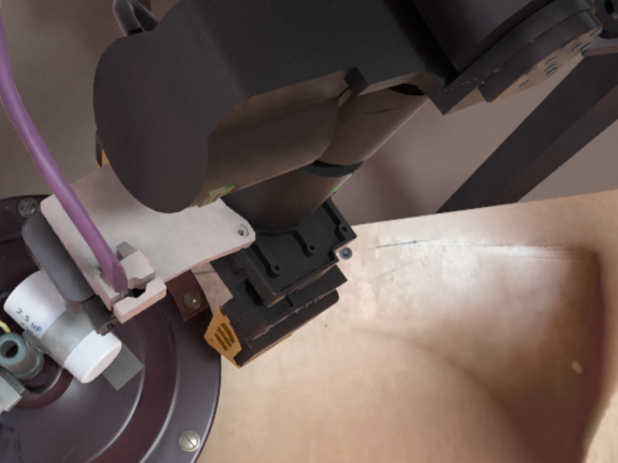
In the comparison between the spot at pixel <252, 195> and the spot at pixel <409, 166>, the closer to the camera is the spot at pixel <252, 195>.
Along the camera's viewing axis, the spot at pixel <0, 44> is 13 in out.
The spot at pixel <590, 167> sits 59 in from the camera.
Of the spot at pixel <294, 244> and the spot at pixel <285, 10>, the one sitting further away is the spot at pixel <294, 244>.
